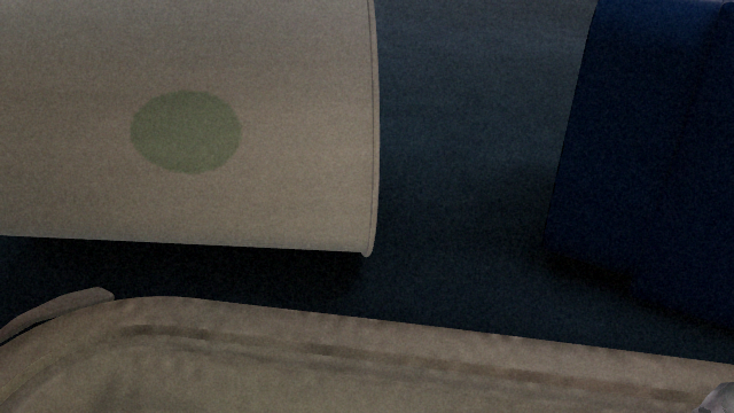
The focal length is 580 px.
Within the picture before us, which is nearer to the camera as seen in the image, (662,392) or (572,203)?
(662,392)

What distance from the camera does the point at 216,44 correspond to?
0.349 feet

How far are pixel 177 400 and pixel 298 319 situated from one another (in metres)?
0.024

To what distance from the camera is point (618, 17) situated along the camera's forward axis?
0.358ft

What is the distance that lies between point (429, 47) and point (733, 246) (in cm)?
23.5

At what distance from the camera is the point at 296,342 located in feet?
0.332

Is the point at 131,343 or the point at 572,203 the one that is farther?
the point at 572,203

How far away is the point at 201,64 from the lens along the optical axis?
0.105 meters

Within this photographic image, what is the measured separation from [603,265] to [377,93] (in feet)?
0.221

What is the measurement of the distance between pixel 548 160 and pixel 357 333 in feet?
0.382

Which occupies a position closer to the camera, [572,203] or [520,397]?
[520,397]

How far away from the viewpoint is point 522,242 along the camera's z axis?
0.147 m

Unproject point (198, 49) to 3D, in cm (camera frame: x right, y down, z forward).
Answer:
(-3.0, -2.8, 10.6)

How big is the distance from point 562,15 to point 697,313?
1.177 ft

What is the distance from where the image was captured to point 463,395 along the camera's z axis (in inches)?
3.68

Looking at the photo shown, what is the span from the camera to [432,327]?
0.105 meters

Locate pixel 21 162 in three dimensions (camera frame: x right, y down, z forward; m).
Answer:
(-0.064, -0.008, 0.108)

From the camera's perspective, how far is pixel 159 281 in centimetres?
12.6

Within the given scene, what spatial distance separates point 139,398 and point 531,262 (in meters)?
0.090

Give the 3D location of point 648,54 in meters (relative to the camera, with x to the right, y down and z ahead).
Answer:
(0.052, -0.028, 0.108)

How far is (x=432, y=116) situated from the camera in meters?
0.226
